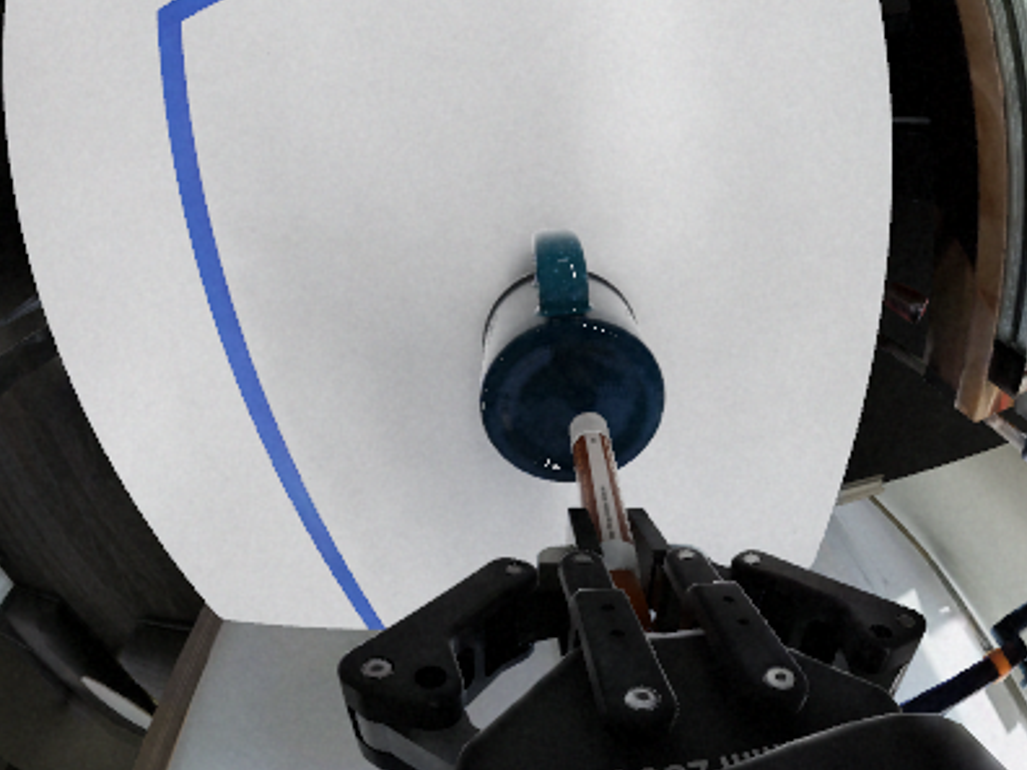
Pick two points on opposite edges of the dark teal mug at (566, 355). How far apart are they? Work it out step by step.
True size ≈ 8.9 cm
Opposite edges: (480, 399), (635, 321)
Size in the image = √((635 − 480)² + (399 − 321)²) = 174 px
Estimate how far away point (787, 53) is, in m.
0.212
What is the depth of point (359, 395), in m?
0.324
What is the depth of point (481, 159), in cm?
25.0
